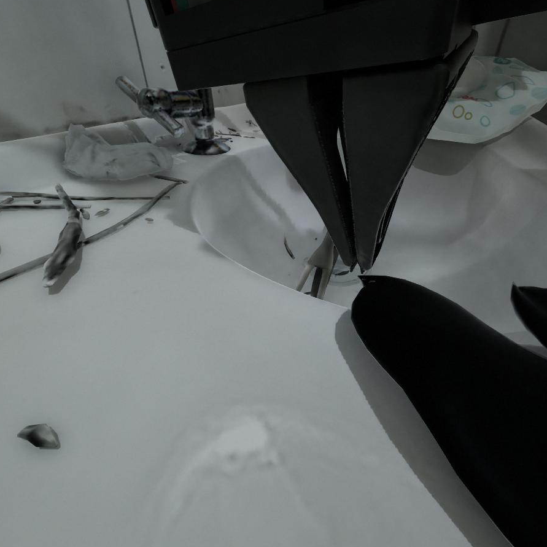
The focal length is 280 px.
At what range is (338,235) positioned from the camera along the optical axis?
104 mm

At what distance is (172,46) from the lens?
0.073 metres

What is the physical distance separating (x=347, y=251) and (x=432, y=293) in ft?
0.159

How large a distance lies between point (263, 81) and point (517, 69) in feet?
1.278

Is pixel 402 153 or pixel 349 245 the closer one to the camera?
pixel 402 153

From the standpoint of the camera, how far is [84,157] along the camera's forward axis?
0.177 metres

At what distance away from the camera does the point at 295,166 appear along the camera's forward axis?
0.277 feet

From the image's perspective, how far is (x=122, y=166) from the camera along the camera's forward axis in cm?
17.5

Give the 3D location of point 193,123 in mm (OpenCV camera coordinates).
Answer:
(-68, -129, 243)

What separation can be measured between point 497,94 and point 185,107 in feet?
1.003

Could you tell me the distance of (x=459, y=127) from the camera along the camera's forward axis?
0.941 ft

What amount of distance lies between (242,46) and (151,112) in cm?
16.8

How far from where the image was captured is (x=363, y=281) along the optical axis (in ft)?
0.239

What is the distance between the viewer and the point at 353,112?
2.46 inches

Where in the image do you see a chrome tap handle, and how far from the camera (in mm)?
(156, 99), 196 mm

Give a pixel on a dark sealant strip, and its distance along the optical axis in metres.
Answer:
(49, 279), 0.080 metres

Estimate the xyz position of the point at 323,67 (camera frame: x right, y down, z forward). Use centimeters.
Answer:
(1.0, -4.2, 5.8)

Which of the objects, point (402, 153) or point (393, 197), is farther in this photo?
point (393, 197)
